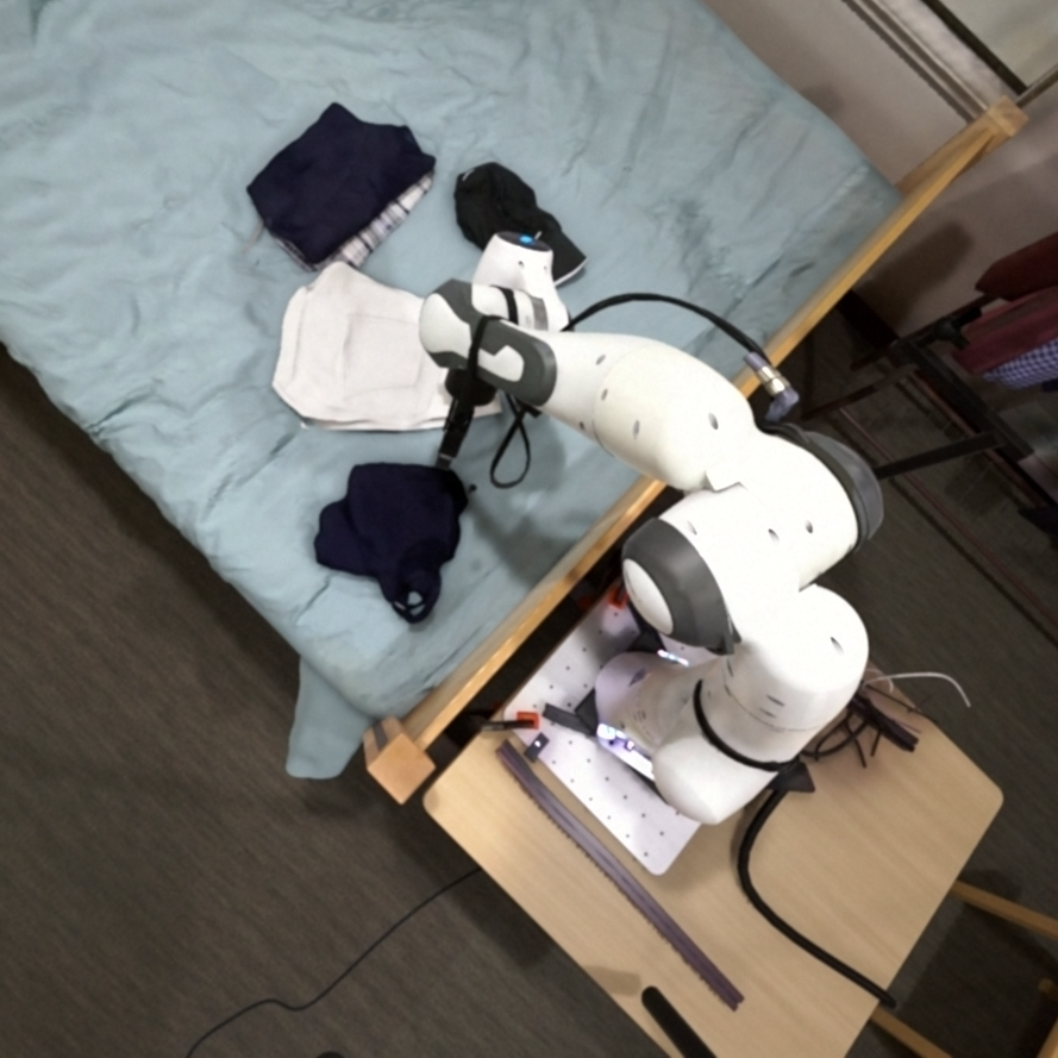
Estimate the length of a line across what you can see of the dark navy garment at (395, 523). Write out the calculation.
Actual size: about 19.8 cm
Edge pixels: (346, 491), (451, 560)
Size in the image = sqrt((451 - 346)^2 + (560 - 491)^2) = 126 px
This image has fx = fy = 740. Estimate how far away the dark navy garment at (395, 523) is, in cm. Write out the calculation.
Depth = focal length * actual size / size in the image = 740 * 19.8 / 126 = 116.3 cm
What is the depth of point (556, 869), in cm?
112.9
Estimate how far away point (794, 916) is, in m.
1.18
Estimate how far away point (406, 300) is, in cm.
126.1
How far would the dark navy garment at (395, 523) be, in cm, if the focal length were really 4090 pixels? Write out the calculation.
Depth = focal length * actual size / size in the image = 4090 * 19.8 / 126 = 642.7 cm
